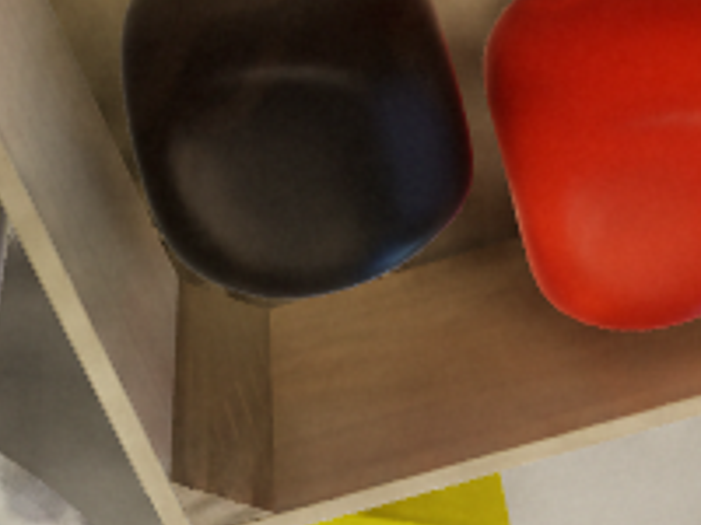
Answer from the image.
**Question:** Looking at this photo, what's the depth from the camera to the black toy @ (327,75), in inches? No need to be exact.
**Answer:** 11

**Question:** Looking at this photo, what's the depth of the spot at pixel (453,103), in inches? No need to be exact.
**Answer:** 11

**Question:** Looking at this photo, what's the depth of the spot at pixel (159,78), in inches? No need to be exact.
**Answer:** 11

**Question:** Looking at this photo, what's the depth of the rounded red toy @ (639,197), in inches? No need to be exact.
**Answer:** 11

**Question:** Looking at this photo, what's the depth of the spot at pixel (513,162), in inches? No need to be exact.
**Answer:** 12

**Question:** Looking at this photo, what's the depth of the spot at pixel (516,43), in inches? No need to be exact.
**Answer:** 12

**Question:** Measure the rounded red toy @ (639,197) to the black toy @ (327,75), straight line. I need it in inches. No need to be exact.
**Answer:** 2

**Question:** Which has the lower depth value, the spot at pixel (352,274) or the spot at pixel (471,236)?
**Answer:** spot at pixel (352,274)

